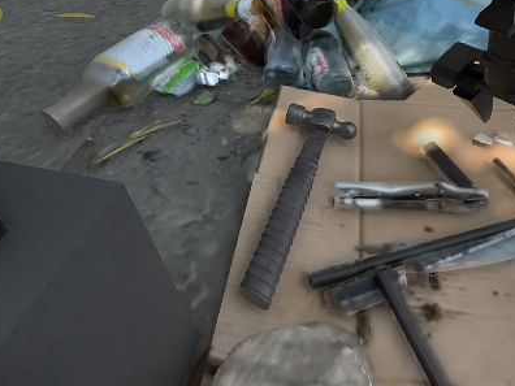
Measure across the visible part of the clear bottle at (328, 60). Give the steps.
True size ≈ 8.0 cm
Endpoints: (304, 69), (343, 56)
Apparent size = √((343 − 304)² + (69 − 56)²) = 41 px
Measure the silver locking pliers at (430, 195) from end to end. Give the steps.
True size ≈ 19.8 cm
Endpoints: (333, 192), (488, 198)
Apparent size = √((488 − 333)² + (198 − 192)²) = 155 px
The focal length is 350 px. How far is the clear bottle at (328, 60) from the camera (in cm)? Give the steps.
Depth = focal length × true size ÷ apparent size = 350 × 8.0 ÷ 41 = 68.3 cm
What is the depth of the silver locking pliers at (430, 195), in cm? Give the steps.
Depth = focal length × true size ÷ apparent size = 350 × 19.8 ÷ 155 = 44.7 cm
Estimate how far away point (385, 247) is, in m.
0.415
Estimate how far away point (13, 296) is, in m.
0.148
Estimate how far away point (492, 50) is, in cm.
35.4
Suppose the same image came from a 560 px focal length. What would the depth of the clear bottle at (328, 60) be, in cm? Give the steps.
Depth = focal length × true size ÷ apparent size = 560 × 8.0 ÷ 41 = 109.3 cm
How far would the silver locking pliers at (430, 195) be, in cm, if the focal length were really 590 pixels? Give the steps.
Depth = focal length × true size ÷ apparent size = 590 × 19.8 ÷ 155 = 75.4 cm
